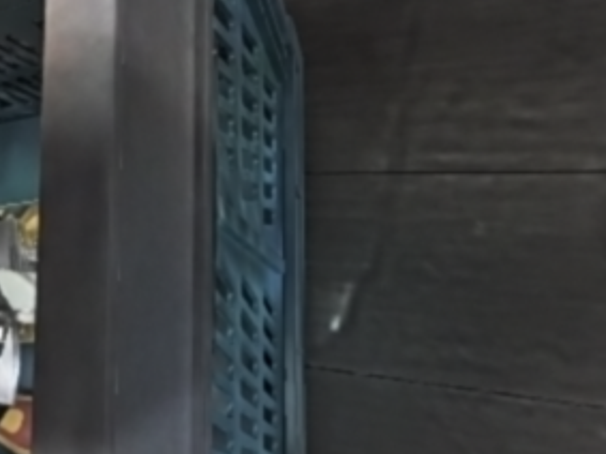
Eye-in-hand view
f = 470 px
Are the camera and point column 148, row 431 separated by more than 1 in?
Yes
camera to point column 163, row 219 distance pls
Approximately 2.6 in.
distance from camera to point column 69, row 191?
Maybe 2.0 in.
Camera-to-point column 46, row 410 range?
Maybe 1.8 in.
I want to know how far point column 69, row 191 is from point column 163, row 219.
Roughly 0.6 in in a straight line.
